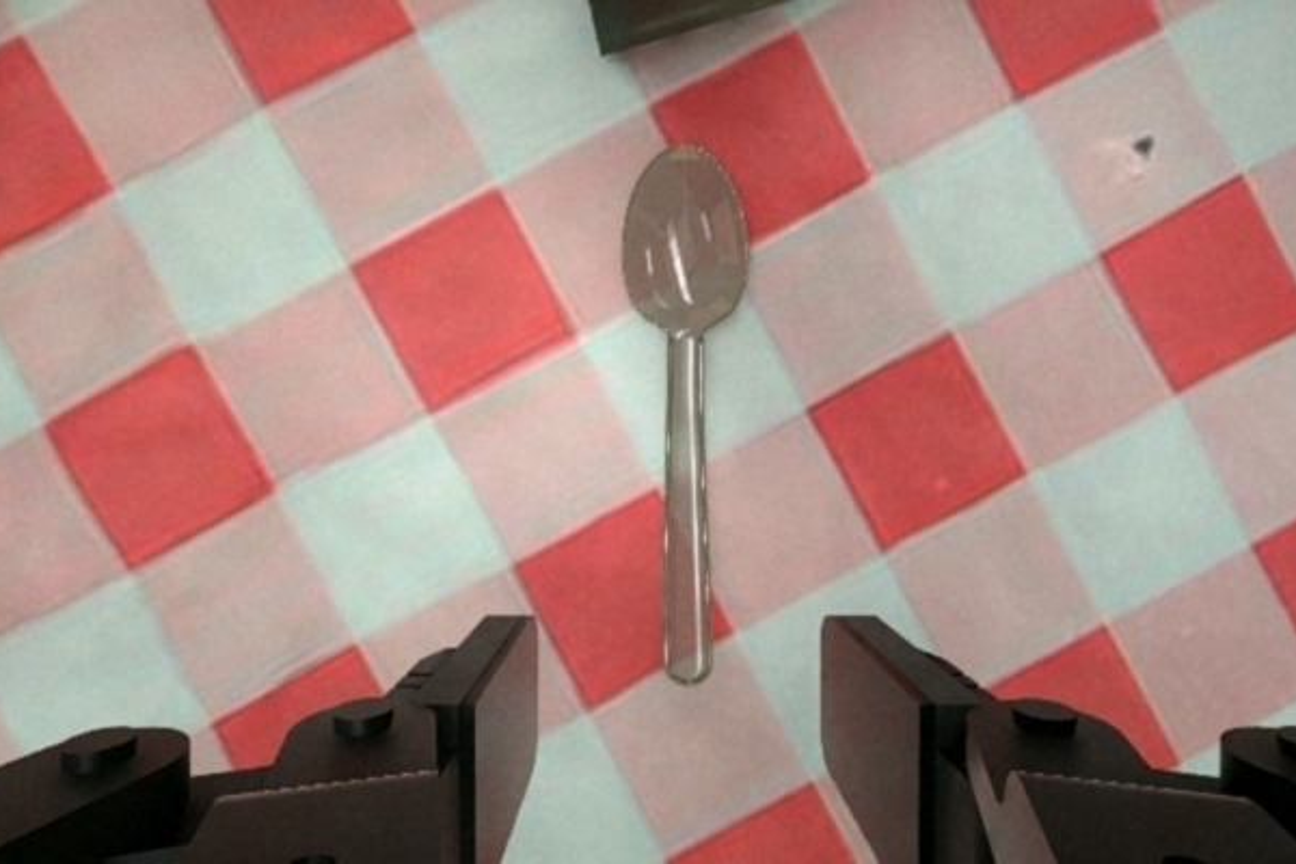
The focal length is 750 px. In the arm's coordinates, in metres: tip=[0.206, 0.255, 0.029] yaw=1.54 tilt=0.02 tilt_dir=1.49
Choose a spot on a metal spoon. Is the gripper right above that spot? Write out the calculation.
Metal spoon: pixel (679, 184)
Where the gripper would land: (659, 579)
Error right in the picture: about 0.004 m
Error up in the picture: about 0.093 m
Picture right, in the arm's axes = (cos(yaw), sin(yaw)) = (cos(1.54), sin(1.54)) = (0.031, 1.000)
Picture up, in the arm's axes = (-sin(yaw), cos(yaw)) = (-1.000, 0.031)
Move = error right * picture right + error up * picture up = 0.004 * (0.031, 1.000) + 0.093 * (-1.000, 0.031) = (-0.093, 0.007) m
Goal = tip + move = (0.206, 0.255) + (-0.093, 0.007) = (0.113, 0.262) m
Distance to move = sqrt((-0.093)^2 + 0.007^2) = 0.093 m
Lined up (within 0.02 m)? 0.093 >= 0.02, so no
